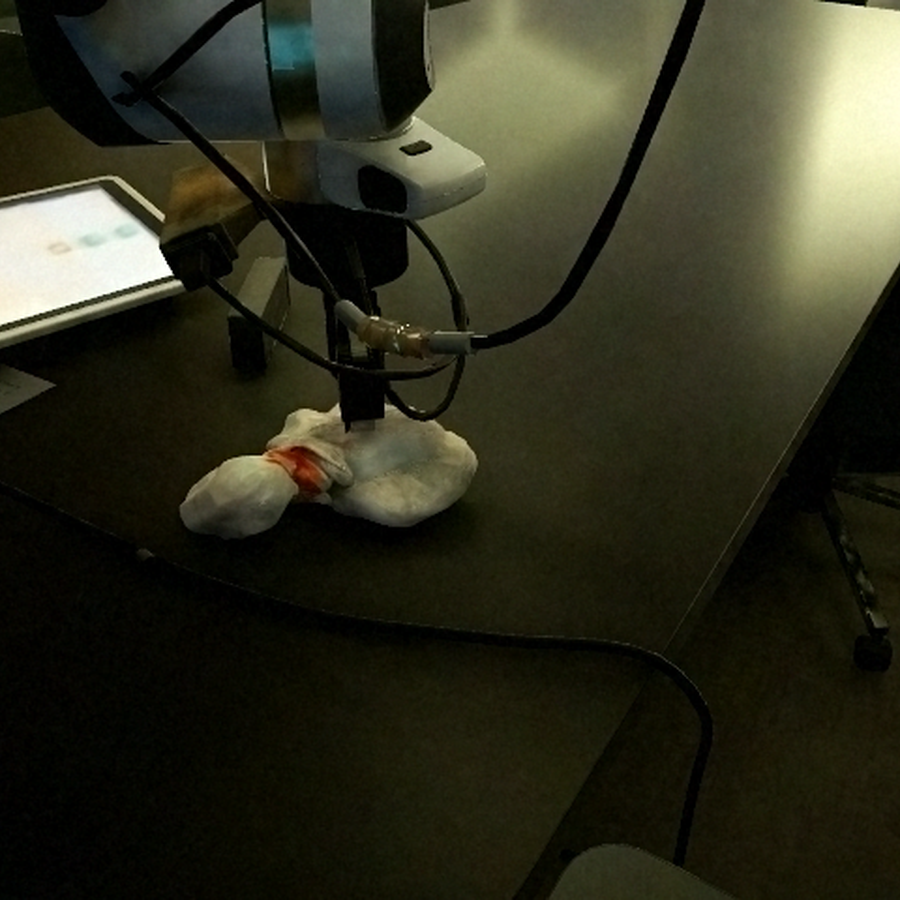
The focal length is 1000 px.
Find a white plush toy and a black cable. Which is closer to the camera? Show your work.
White plush toy: at (415, 479), depth ≈ 66.0 cm
Black cable: at (372, 625), depth ≈ 58.3 cm
Depths: 58.3 < 66.0
Closer to the camera: black cable
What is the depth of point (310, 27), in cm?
43.2
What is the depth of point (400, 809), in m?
0.494
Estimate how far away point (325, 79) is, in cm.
44.4
